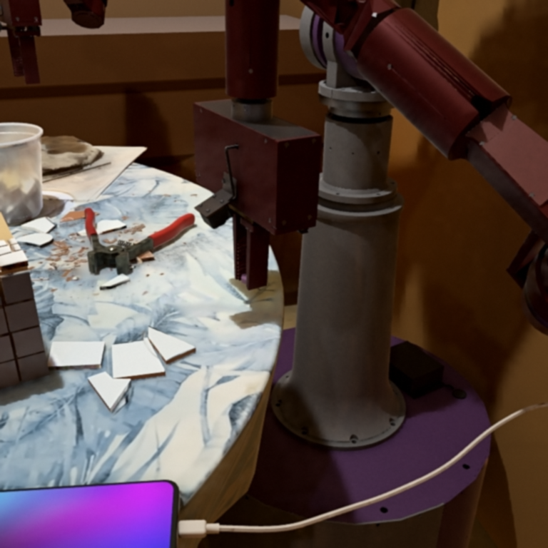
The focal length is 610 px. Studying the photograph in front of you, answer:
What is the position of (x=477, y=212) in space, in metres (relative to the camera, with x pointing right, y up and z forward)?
(0.388, 0.118, 1.175)

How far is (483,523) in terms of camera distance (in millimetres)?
1287

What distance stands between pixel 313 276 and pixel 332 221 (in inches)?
4.18

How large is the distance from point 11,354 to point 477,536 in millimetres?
1097

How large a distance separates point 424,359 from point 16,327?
89.7cm

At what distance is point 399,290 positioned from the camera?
1.54 meters

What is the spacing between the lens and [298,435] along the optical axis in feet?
3.53

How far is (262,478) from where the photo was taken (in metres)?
1.00

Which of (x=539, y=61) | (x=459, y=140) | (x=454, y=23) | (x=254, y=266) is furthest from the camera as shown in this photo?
(x=454, y=23)

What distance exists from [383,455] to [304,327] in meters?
0.26

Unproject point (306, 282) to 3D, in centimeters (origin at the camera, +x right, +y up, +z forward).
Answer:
(5.3, -1.3, 100.6)

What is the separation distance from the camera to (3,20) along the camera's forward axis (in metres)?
0.98

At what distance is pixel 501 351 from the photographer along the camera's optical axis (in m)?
1.15

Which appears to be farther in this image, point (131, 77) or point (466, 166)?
point (131, 77)

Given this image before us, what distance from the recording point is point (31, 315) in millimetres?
507

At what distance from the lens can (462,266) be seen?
1249 mm

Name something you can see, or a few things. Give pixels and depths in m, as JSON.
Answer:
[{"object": "white tile", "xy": [115, 391], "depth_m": 0.514}, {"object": "white shard", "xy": [46, 224], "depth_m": 0.830}, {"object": "white charging cable", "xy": [196, 526], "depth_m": 0.391}, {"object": "red handled tile nippers", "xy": [126, 253], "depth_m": 0.712}]
